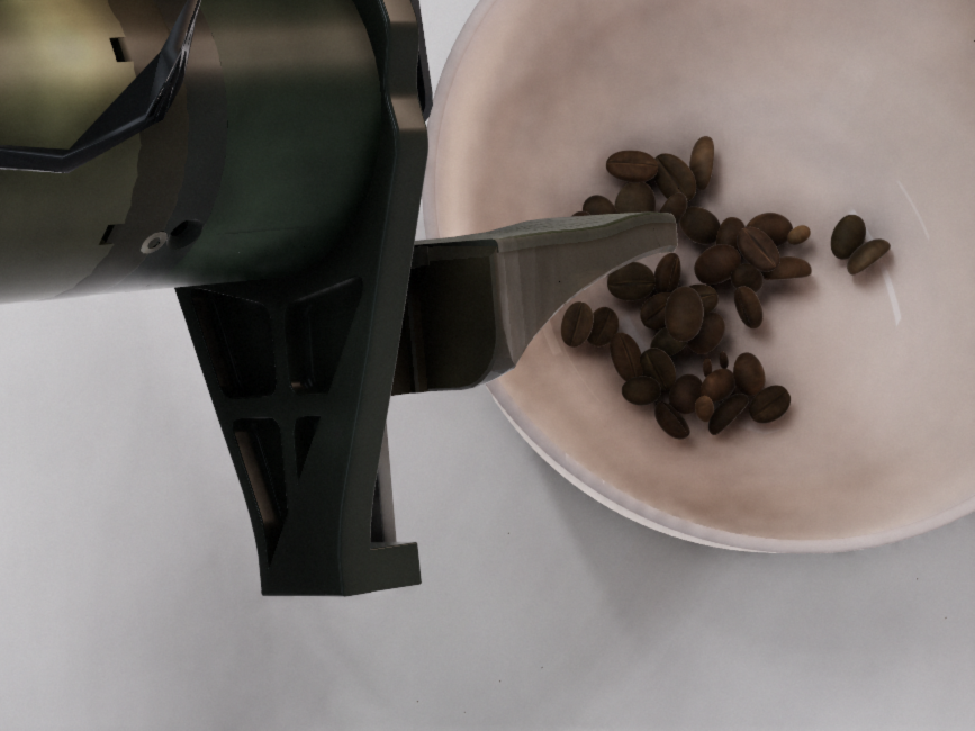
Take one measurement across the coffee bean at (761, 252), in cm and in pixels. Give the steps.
Physical size ~ 1.1 cm
Endpoints: (740, 231), (776, 267)
Size in pixels = sqrt((776 - 740)**2 + (267 - 231)**2) = 51 px
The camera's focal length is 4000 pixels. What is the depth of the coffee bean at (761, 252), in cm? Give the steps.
Depth = focal length * physical size / size in pixels = 4000 * 1.1 / 51 = 86.3 cm
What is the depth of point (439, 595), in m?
0.854
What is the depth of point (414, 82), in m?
0.649
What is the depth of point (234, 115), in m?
0.621
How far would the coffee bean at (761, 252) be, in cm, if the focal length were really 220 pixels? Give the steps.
Depth = focal length * physical size / size in pixels = 220 * 1.1 / 51 = 4.7 cm
